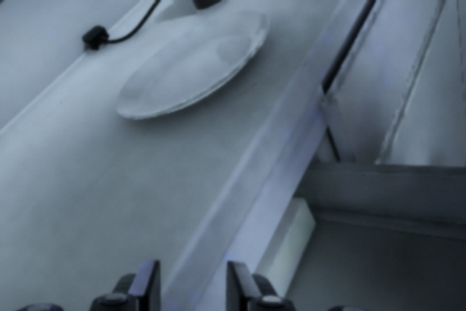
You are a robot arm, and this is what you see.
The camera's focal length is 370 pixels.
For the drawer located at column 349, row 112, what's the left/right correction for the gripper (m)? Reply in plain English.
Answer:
Taken left-right from the claw, the drawer located at column 349, row 112 is located 0.173m to the right.
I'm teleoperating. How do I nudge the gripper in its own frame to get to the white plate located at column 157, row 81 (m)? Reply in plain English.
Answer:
In the end effector's own frame, reaching the white plate located at column 157, row 81 takes a move of 0.044m to the left, 0.135m up and 0.326m forward.
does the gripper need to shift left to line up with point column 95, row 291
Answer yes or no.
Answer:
yes
